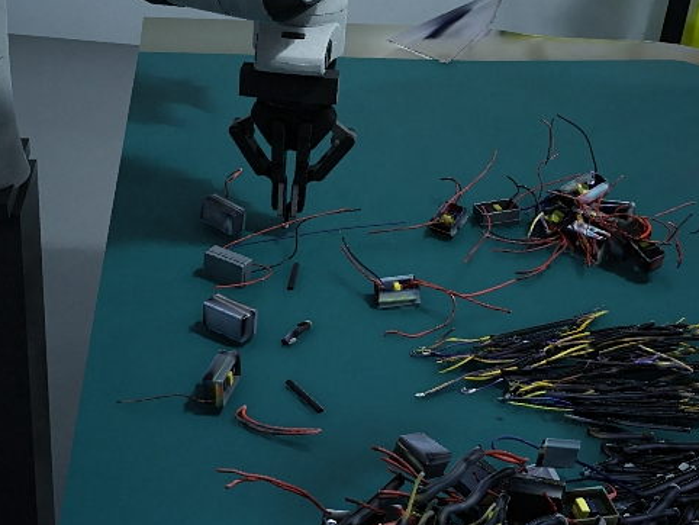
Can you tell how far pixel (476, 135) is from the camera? 5.2ft
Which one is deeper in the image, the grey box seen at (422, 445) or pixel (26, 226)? pixel (26, 226)
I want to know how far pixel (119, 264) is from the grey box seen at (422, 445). 1.5ft
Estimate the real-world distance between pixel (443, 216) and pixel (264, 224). 0.6ft
